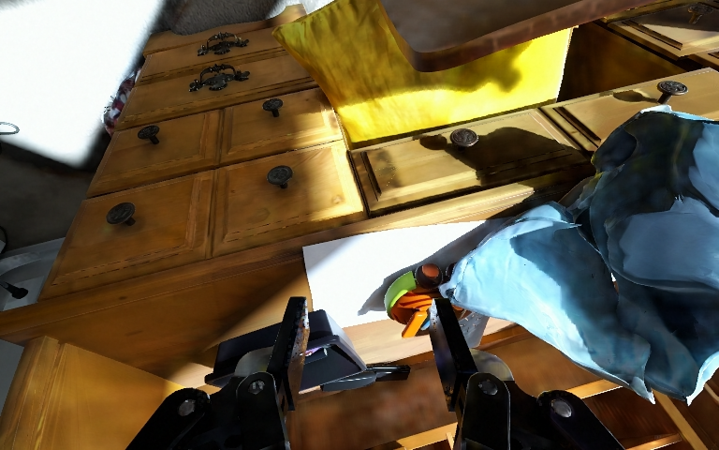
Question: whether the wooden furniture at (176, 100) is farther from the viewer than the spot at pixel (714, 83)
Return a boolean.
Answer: True

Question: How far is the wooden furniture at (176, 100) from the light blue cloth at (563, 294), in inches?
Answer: Somewhere around 25.3 in.

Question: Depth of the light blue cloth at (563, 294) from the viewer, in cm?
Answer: Looks like 31.3 cm.

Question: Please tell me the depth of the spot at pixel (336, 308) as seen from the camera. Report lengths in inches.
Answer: 16.0 in, roughly.

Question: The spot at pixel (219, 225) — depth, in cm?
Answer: Roughly 36.3 cm.

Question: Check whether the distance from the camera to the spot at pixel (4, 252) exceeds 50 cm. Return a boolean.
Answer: True

